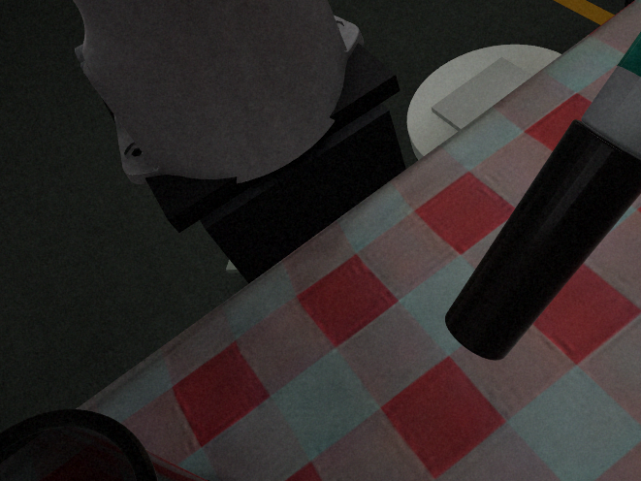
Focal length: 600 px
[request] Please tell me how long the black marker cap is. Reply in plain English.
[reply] 1.7 inches, roughly.
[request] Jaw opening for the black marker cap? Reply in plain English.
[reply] It's about 0.6 inches across.
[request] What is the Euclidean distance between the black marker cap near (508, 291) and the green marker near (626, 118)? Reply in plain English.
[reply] Somewhere around 1.3 inches.
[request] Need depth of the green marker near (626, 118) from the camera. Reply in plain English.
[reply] 3.7 inches.
